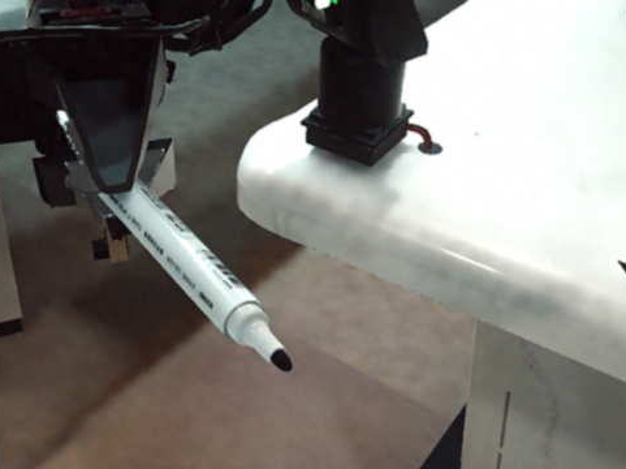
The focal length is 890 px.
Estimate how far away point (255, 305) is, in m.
0.28
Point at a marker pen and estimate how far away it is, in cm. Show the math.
Location: (206, 280)
Edges: (184, 291), (218, 260)
Apparent size = sqrt((218 - 184)^2 + (291 - 260)^2) = 46 px
Physical size: about 1.5 cm
Depth = focal length * physical size / apparent size = 890 * 1.5 / 46 = 29.0 cm
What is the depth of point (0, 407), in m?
1.41
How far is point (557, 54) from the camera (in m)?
0.81
